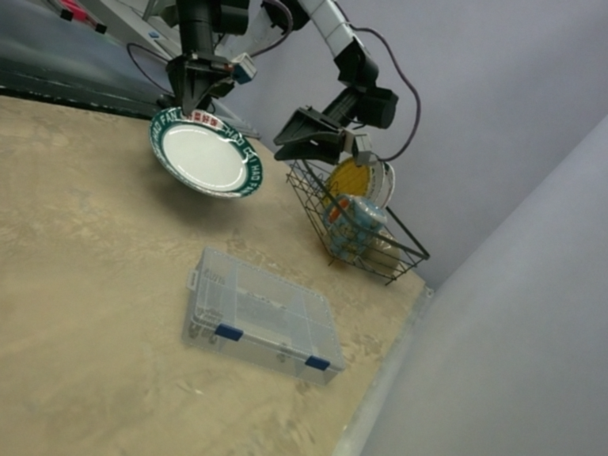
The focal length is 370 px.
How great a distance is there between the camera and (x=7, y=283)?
0.34 m

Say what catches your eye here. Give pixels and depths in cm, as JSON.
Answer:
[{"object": "white plate", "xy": [202, 143], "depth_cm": 65.2}, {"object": "black wire dish rack", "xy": [327, 193], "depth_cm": 78.7}]

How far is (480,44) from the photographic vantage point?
37.99 inches

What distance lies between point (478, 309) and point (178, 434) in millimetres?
381

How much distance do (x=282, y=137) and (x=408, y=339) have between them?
46.5cm

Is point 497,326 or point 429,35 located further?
point 429,35

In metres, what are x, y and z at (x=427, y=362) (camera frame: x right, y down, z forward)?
(0.166, 0.182, 0.504)

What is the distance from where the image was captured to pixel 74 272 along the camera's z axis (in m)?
0.40

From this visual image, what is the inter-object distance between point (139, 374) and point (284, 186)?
0.72m

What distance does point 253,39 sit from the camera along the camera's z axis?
2.837 ft

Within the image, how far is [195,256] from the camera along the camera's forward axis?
0.54 meters

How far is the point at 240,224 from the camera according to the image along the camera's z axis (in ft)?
2.28

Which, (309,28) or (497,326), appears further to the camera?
(309,28)

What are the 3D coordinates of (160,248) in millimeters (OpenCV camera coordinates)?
(-195, 28, 506)

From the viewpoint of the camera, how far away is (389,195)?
3.057ft

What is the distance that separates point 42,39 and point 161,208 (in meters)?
0.59

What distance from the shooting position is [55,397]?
11.43 inches

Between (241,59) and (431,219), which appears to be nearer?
(241,59)
